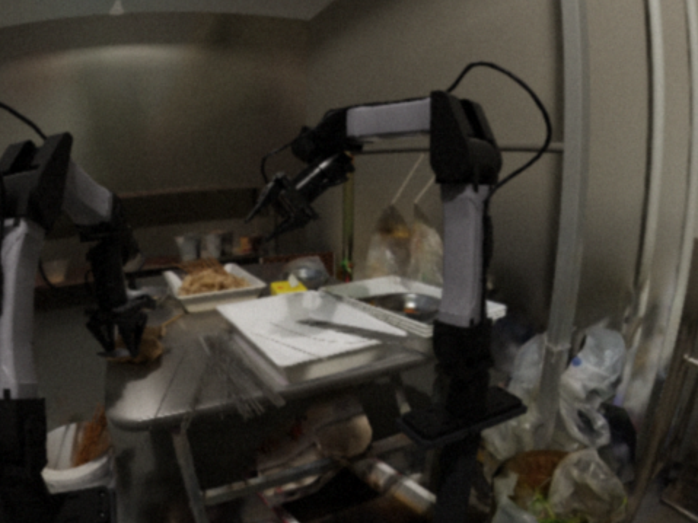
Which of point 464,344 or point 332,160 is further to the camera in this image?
point 332,160

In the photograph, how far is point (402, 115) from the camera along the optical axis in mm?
621

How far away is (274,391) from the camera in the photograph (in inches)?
28.28

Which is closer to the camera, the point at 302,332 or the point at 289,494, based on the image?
the point at 289,494

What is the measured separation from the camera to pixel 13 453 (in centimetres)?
32.8

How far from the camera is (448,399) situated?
0.618m

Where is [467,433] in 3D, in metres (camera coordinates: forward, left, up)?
(0.580, -0.171, -0.246)

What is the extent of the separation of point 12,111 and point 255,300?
73.4cm

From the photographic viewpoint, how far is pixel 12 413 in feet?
1.086

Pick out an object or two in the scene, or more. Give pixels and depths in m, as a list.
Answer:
- metal bowl (311, 273): 1.453 m
- waste bin (557, 478): 0.842 m
- plastic bags (388, 260): 1.312 m
- tray (369, 468): 1.111 m

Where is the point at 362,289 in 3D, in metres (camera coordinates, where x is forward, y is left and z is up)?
(1.186, -0.036, -0.075)

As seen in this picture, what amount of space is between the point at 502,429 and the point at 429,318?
0.347 metres

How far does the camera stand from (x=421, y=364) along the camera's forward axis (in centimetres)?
87.0

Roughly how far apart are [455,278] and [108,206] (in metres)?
0.544

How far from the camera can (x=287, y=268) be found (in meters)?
1.477

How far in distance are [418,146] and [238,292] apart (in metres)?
0.655

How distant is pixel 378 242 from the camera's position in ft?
4.415

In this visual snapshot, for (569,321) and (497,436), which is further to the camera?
(497,436)
